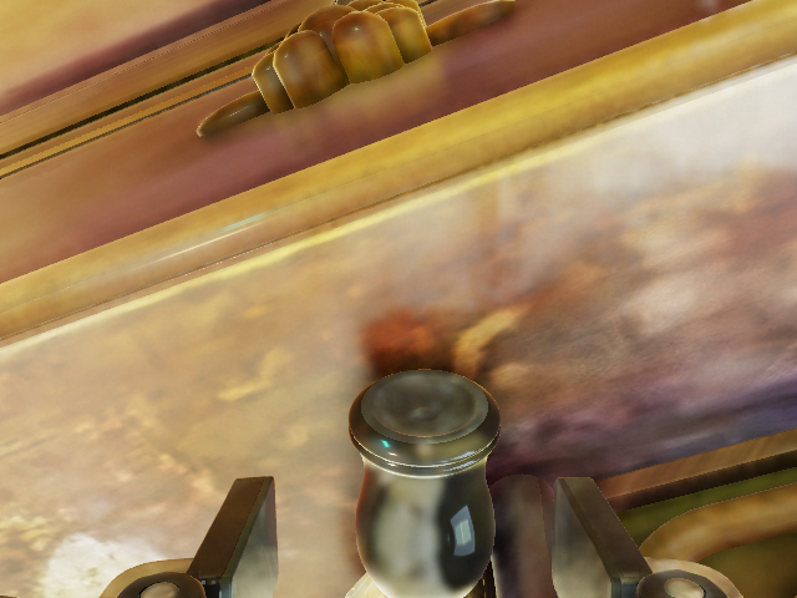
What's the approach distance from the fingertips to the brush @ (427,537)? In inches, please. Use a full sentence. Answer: The remaining forward travel before the fingers are even with the brush @ (427,537) is 1.1 inches.
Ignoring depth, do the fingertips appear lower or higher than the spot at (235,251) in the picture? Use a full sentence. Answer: In the picture, the fingertips appear lower than the spot at (235,251).
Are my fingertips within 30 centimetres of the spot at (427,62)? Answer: yes
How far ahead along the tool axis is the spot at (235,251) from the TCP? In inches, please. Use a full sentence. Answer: The gripper's remaining advance to be level with the spot at (235,251) is 1.6 inches.
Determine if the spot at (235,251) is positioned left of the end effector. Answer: yes
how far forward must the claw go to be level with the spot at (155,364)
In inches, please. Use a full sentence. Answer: Projected onto the approach axis, the distance from the fingertips to the spot at (155,364) comes to 2.0 inches.
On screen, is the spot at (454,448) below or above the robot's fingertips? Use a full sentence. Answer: In the photo, the spot at (454,448) is above the robot's fingertips.
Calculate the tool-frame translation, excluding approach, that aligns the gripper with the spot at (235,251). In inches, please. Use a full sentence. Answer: To line the gripper up with the spot at (235,251) in its own frame, it should move 1.6 inches to the left and 1.9 inches up.
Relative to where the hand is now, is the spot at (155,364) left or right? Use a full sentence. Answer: To line up with the spot at (155,364), the gripper must shift left.
